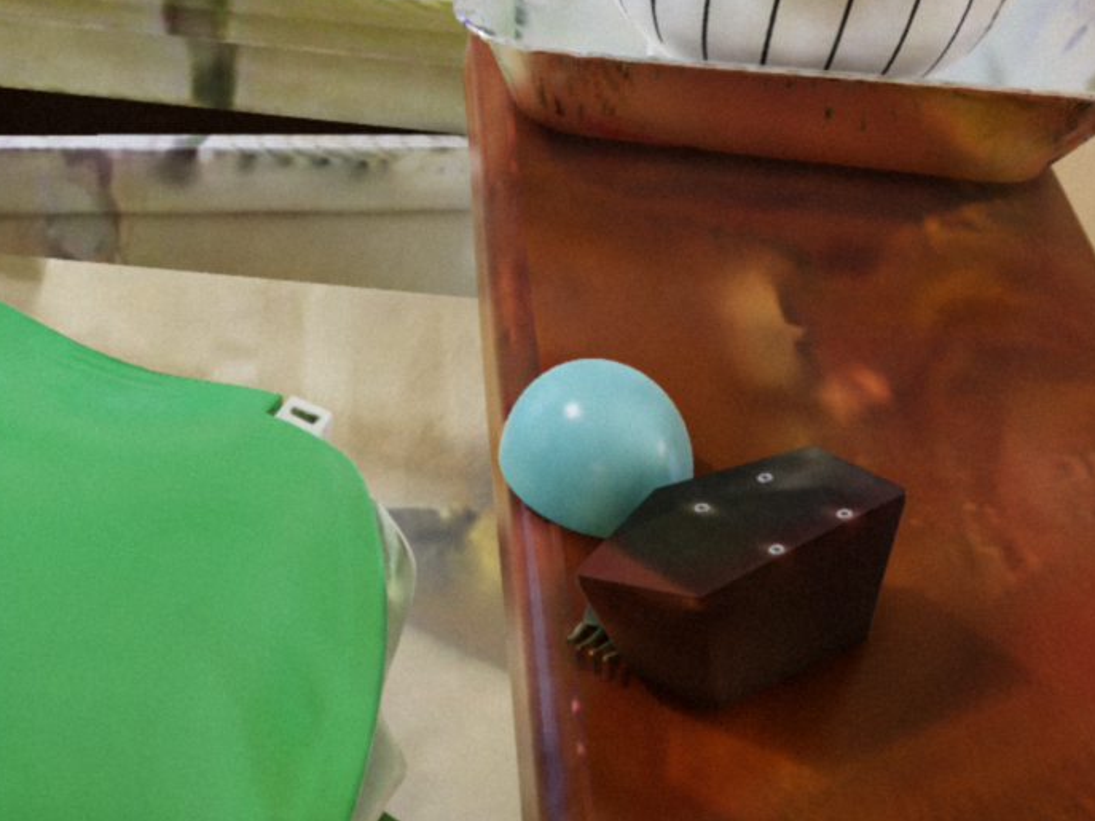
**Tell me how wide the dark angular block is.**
7.0 cm

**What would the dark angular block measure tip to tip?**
10.5 cm

